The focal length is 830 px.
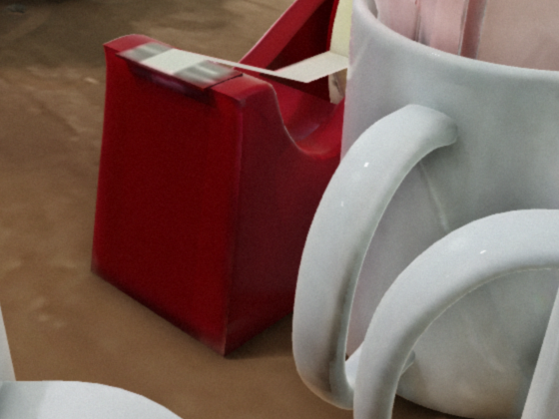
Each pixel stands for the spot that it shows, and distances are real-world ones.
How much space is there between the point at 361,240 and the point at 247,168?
5.8 centimetres

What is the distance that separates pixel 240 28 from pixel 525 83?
0.296 meters

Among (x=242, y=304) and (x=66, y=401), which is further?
(x=242, y=304)

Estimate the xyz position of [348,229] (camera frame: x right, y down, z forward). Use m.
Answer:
(0.014, 0.004, 0.165)

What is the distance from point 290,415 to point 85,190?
0.437ft

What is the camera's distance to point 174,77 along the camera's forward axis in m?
0.212

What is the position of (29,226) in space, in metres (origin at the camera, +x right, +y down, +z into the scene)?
(-0.088, 0.006, 0.289)

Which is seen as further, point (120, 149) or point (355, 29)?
point (120, 149)

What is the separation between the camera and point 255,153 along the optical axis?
0.706 feet

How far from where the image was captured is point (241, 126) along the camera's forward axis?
0.208 meters

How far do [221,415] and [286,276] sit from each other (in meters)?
0.047

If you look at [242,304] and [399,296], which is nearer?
[399,296]

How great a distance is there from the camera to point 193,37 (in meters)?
0.436

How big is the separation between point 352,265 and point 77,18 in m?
0.335

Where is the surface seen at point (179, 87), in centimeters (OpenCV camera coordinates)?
(-2.6, -3.2, 21.6)

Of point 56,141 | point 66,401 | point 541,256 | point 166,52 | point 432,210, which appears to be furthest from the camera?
point 56,141

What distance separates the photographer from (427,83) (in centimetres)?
17.8

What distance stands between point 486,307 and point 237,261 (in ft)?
0.217

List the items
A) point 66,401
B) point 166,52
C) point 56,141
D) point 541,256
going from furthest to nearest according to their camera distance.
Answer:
point 56,141, point 166,52, point 541,256, point 66,401

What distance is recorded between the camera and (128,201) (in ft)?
0.802

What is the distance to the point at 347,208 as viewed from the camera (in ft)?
0.545

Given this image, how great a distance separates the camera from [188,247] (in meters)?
0.233

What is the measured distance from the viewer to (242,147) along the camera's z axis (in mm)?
211
